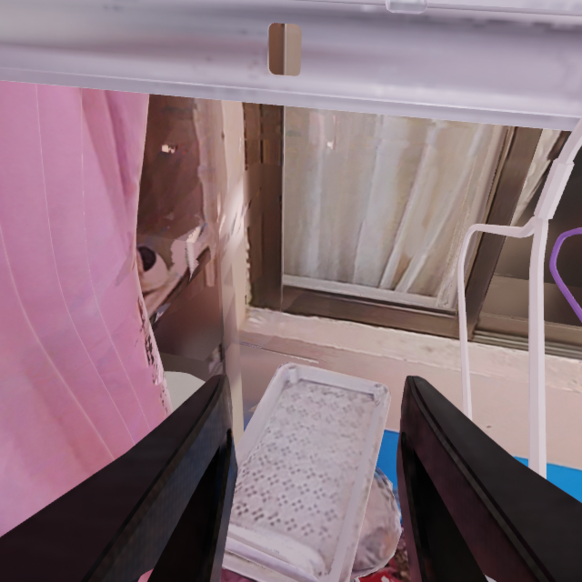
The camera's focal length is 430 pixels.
* **measured fingertip distance to the white plastic hanger seen at (535, 463):** 97 mm.
* **lateral move to align with the point at (48, 56):** 127 mm left.
* **fingertip-to-point at (46, 45) distance:** 216 mm.
* **camera range to the point at (48, 56):** 207 mm.
* **the point at (48, 56) up/down from approach axis (gripper frame):** 64 mm up.
